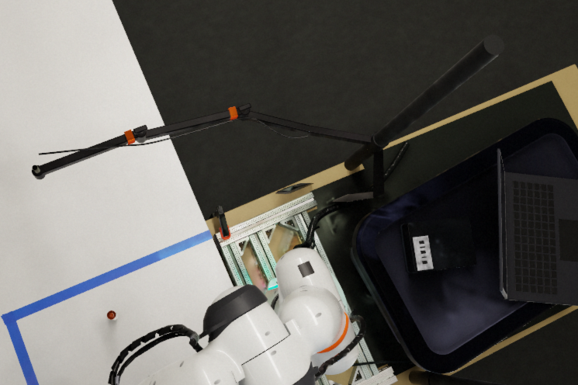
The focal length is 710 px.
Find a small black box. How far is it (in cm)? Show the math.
Position in the image: (444, 237)
Opposite edges: (402, 249), (473, 239)
Span in the image = √((473 - 402)² + (249 - 239)²) = 72 px
Physical span ≈ 16.3 cm
Depth = focal length × physical span / span in the image = 710 × 16.3 / 72 = 160.7 cm
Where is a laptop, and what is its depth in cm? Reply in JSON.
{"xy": [549, 241], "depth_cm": 170.3}
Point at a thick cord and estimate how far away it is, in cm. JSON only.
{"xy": [316, 219], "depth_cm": 181.3}
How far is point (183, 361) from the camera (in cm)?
107.3
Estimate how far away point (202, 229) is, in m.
1.780
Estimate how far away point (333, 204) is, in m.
1.836
